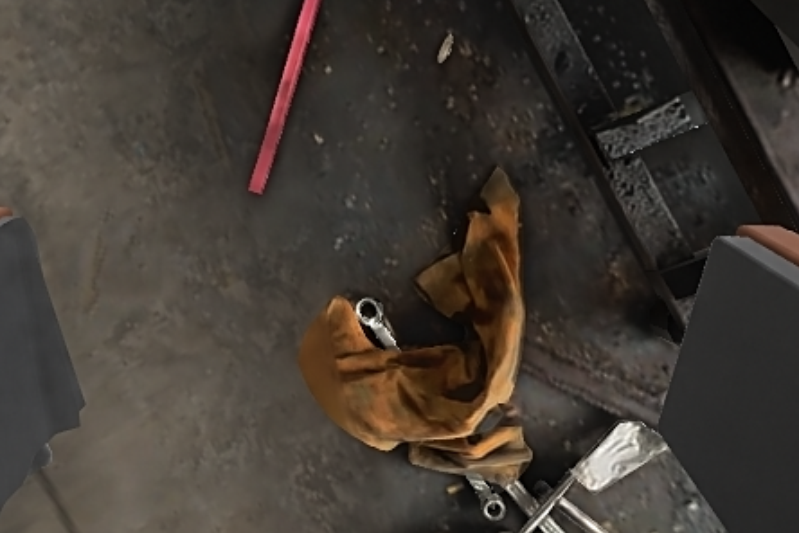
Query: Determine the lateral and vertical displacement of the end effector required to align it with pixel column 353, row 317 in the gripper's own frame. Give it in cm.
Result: left by 0.9 / down by 19.2
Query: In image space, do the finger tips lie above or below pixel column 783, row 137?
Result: below
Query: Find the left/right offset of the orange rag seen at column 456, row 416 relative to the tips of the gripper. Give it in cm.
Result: right by 7.3
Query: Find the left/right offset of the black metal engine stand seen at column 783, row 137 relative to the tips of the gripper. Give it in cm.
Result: right by 15.0
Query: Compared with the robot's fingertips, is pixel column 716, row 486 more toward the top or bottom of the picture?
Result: bottom
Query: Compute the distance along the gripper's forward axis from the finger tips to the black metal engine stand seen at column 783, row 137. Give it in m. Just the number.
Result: 0.163
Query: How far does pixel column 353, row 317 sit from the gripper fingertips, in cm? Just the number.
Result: 42.0
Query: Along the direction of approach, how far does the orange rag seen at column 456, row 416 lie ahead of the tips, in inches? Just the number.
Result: 12.7
